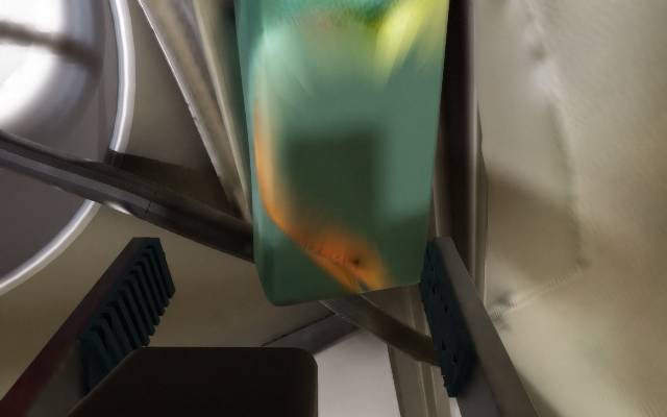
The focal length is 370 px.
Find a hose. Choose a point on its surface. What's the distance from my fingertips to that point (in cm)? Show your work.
Where the fingertips would meet: at (293, 265), depth ≈ 12.9 cm
Hose: at (110, 187), depth ≈ 15.8 cm
Ahead = object depth - fingertip depth = 15.8 - 12.9 = 2.9 cm
Right of the fingertips ≈ -8.1 cm
Down from the fingertips ≈ -2.9 cm
Straight-line distance = √(ahead² + right² + down²) = √(2.9² + (-8.1)² + (-2.9)²) = 9.1 cm
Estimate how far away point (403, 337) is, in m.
0.227
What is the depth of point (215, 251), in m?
0.221
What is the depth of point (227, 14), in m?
0.112
